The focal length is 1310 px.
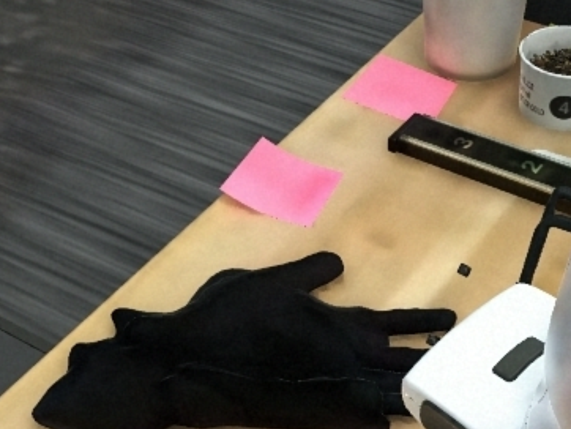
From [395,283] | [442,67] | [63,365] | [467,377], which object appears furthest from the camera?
[442,67]

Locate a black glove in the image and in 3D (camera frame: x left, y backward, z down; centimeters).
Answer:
[155, 385], at (8.4, -83.9, 11.0)

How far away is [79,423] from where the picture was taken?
83.2 cm

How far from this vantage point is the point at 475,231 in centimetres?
98.7

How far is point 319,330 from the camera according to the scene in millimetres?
873

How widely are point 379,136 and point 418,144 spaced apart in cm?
4.7

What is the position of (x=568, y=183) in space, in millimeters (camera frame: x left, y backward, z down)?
(-217, -1005, -24)

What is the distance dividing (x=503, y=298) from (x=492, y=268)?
1.583ft

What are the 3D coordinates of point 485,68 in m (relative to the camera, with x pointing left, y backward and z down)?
(-0.173, -1.138, -0.127)

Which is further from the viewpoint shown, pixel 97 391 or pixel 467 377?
pixel 97 391

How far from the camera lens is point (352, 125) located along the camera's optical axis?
3.609 feet

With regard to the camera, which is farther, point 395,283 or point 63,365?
point 395,283

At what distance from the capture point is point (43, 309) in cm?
245.9

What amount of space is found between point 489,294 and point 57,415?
31.5cm

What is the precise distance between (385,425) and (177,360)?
143 millimetres

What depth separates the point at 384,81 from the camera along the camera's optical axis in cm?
114.9

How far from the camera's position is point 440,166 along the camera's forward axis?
104.6cm

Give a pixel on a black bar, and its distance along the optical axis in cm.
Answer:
(529, 172), 101.8 cm

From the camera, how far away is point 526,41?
1.095 metres

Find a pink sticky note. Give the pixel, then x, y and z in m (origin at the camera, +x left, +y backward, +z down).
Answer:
(303,183), at (-0.014, -1.037, -0.024)

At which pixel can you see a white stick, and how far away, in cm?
[557, 156], 103.2 cm
